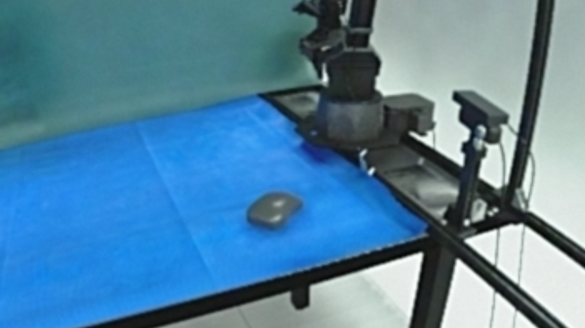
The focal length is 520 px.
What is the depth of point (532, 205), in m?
1.047
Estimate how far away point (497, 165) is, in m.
1.123
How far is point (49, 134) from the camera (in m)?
1.125
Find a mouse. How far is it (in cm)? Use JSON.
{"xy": [257, 213], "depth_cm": 76.5}
